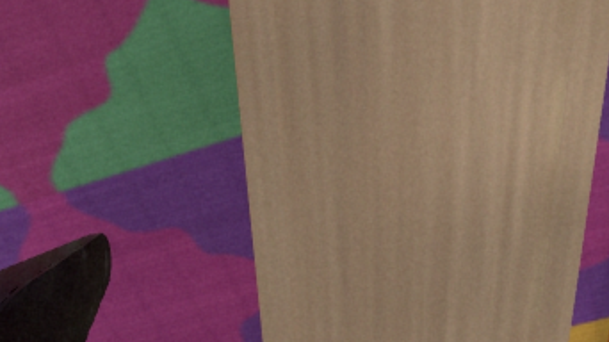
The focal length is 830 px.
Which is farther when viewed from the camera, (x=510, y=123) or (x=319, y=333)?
(x=319, y=333)

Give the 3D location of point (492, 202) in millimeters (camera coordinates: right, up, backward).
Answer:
(42, -7, -187)

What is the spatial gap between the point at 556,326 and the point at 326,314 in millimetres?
56

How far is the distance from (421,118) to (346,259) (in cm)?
3.9

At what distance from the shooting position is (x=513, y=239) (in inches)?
7.54

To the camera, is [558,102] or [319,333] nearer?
[558,102]

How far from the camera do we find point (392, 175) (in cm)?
18.5

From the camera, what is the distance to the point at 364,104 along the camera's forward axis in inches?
6.97

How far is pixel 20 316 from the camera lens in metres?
0.093

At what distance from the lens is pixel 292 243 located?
0.194 metres

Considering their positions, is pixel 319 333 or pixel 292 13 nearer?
pixel 292 13

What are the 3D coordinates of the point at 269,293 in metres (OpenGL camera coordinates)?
(-0.008, -0.030, -0.201)

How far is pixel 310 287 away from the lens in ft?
0.655

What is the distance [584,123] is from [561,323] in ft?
0.175

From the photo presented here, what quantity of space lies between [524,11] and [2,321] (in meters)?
0.119

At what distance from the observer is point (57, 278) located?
10.6 centimetres

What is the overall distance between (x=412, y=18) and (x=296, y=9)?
0.023 metres

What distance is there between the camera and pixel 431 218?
7.46 inches

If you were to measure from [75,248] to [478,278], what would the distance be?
11.1 centimetres

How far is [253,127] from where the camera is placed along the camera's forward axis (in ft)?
0.591

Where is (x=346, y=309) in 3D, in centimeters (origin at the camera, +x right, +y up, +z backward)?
(1.0, -3.4, -20.2)
